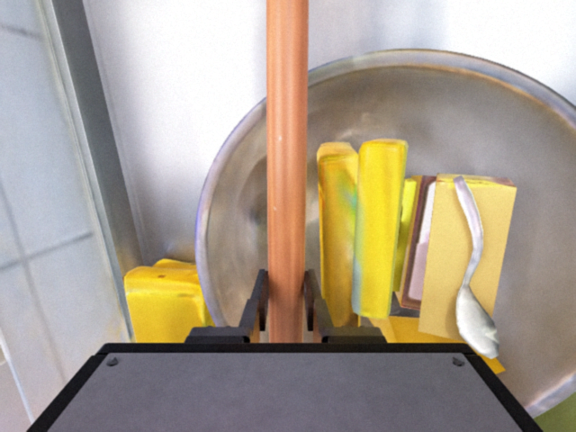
Question: what depth is the yellow pack located at <335, 155> at
I need it in metres. Tell me briefly.
Answer: 0.217 m or so.

Question: Is the separation between the spoon located at <475, 326> and the camera under 0.1 m? Reply YES or NO.
Answer: NO.

Question: What's the depth to the spot at pixel <124, 156>, in metres? Answer in a sentence.
Answer: The camera is 0.370 m from the spot at pixel <124, 156>.

Question: How far do you reckon the long brown wooden rolling pin located at <286, 252> is from the spoon located at <475, 326>, in metres? Tell me briefly.
Answer: Roughly 0.151 m in a straight line.

Question: What is the range offset of the spot at pixel <563, 278> behind the spot at pixel <527, 117>, in metres? Tell me briefly.
Answer: By about 0.035 m.

Question: Can you tell how far the long brown wooden rolling pin located at <286, 252> is from the camera, in metres? Tell me briefly.
Answer: Close to 0.194 m.

